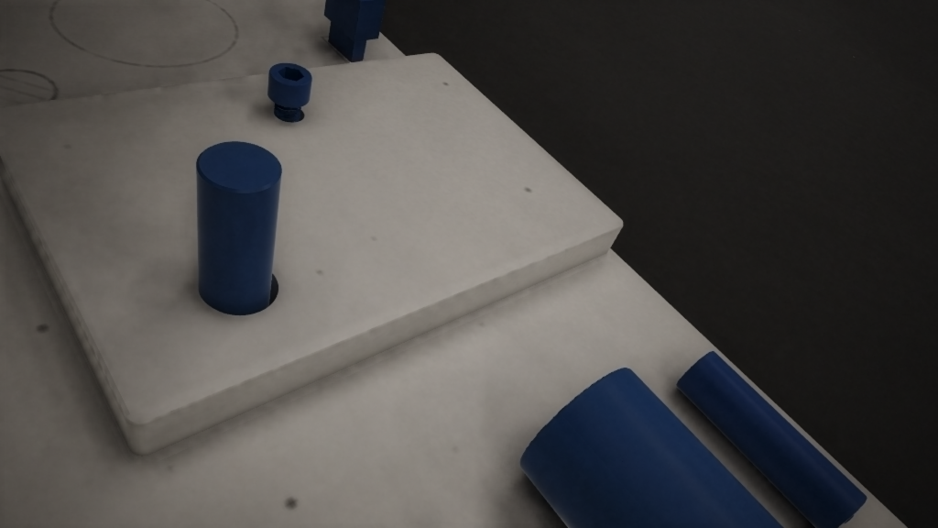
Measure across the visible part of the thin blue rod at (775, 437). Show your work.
Real size: about 1.4 cm
Edge pixels: (751, 462), (790, 423)
Apparent size = sqrt((790 - 751)^2 + (462 - 423)^2) = 55 px
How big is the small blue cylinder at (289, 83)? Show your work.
Real size: about 1.7 cm
Edge pixels: (287, 121), (291, 63)
Apparent size = sqrt((291 - 287)^2 + (121 - 63)^2) = 58 px
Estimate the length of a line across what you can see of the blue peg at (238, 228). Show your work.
Real size: about 1.5 cm
Edge pixels: (197, 228), (276, 228)
Apparent size = 276 - 197 = 79 px
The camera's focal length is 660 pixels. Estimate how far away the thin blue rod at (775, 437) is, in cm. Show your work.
Distance = focal length * real size / apparent size = 660 * 1.4 / 55 = 16.8 cm
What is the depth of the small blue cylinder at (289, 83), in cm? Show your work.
Distance = focal length * real size / apparent size = 660 * 1.7 / 58 = 19.3 cm
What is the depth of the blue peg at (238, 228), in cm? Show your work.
Distance = focal length * real size / apparent size = 660 * 1.5 / 79 = 12.5 cm
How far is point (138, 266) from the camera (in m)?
0.15
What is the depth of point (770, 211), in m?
0.28
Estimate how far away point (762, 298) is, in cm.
23.8
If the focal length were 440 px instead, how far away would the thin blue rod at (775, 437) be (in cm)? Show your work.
Distance = focal length * real size / apparent size = 440 * 1.4 / 55 = 11.2 cm
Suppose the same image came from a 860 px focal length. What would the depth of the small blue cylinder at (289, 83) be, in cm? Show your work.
Distance = focal length * real size / apparent size = 860 * 1.7 / 58 = 25.2 cm
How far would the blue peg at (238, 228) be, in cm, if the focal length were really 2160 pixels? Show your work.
Distance = focal length * real size / apparent size = 2160 * 1.5 / 79 = 41.0 cm
